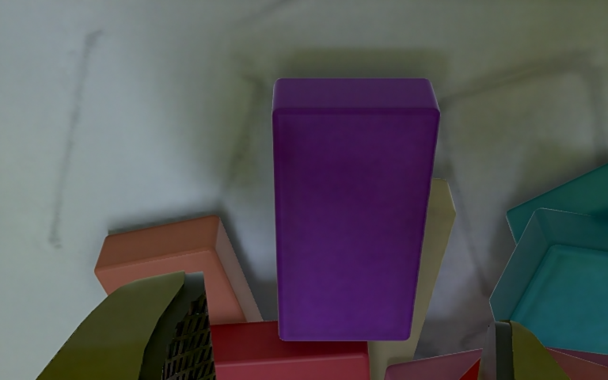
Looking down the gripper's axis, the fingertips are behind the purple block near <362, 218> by 2.2 cm.
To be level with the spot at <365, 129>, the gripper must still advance 2.2 cm.
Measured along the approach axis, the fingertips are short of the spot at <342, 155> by 2.2 cm.
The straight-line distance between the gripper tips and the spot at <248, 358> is 4.6 cm.
